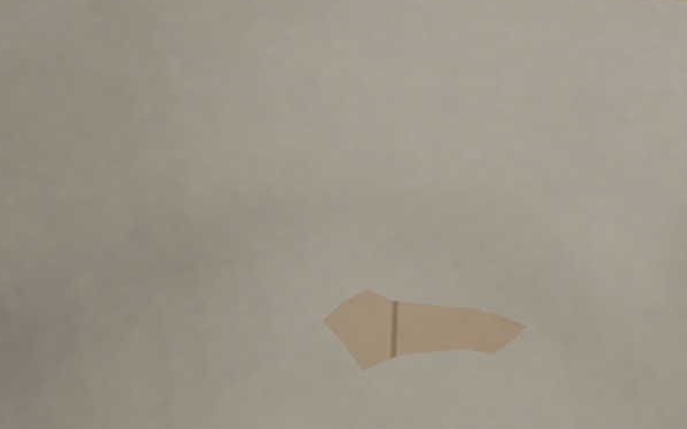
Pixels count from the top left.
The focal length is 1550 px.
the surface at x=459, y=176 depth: 5.0 in
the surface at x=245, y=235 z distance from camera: 4.9 in
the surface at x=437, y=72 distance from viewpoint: 5.2 in
